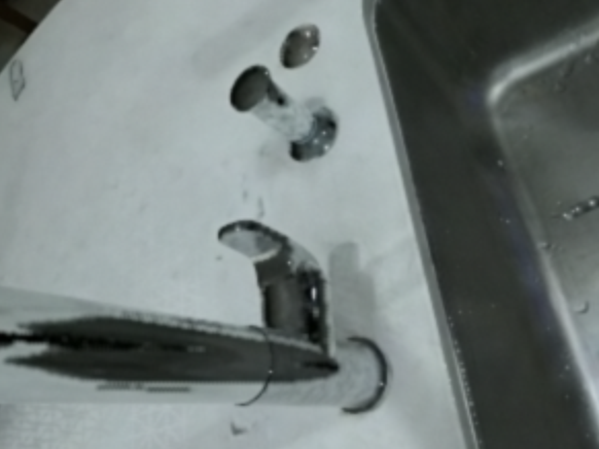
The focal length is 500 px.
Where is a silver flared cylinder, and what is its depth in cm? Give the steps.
Pixel: (264, 93)
Edge pixels: (238, 77), (300, 138)
Size in the image = √((300 - 238)² + (138 - 77)²) = 87 px
Actual size ≈ 6.7 cm
Depth = focal length × actual size / size in the image = 500 × 6.7 / 87 = 38.5 cm
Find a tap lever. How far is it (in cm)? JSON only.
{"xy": [272, 248], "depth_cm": 28.8}
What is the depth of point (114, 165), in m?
0.582
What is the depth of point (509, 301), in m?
0.471
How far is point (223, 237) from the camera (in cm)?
27.0
